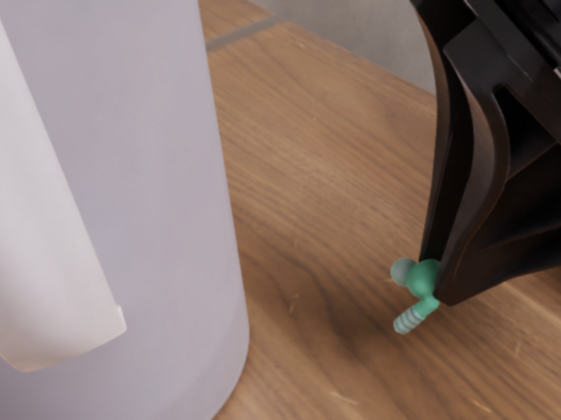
What's the distance from my viewpoint to the surface at <71, 230>?

5.1 inches

Tell me the distance from the camera to the earbud at <403, 274>.

10.0 inches

distance camera the surface at <375, 356>

11.9 inches

If I'm looking through this camera, how far away is the surface at <529, 409>?

10.7 inches

